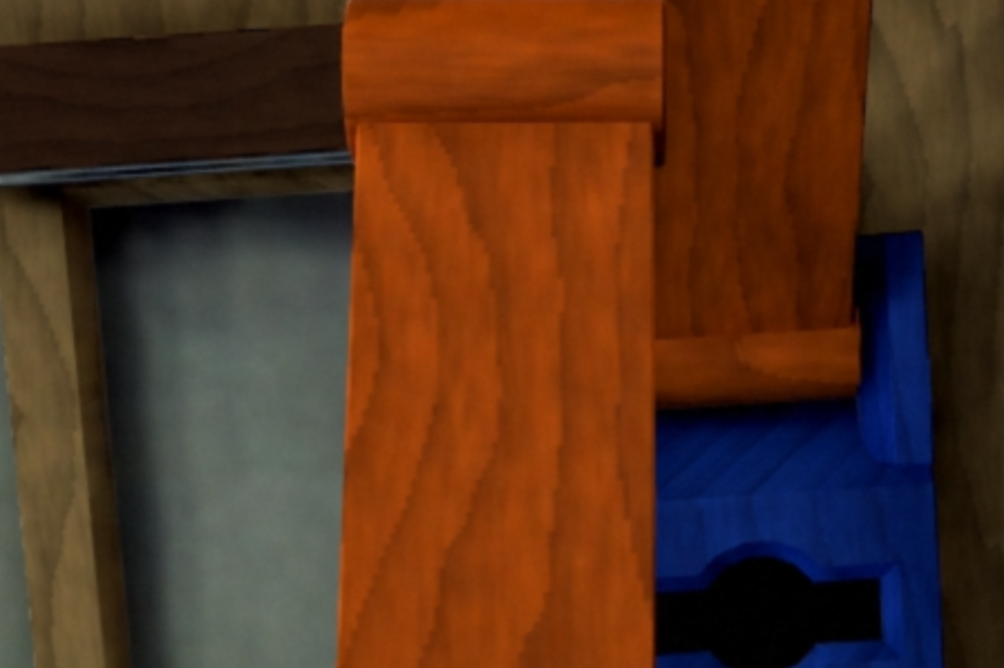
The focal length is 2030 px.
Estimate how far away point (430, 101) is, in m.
0.163
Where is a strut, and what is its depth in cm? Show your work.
Pixel: (502, 240)
Opposite edges: (342, 493), (654, 498)
Apparent size = sqrt((654 - 342)**2 + (498 - 493)**2) = 312 px
Actual size ~ 2.4 cm
Depth = focal length * actual size / apparent size = 2030 * 2.4 / 312 = 15.6 cm
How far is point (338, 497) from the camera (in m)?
0.260
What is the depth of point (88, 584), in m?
0.252
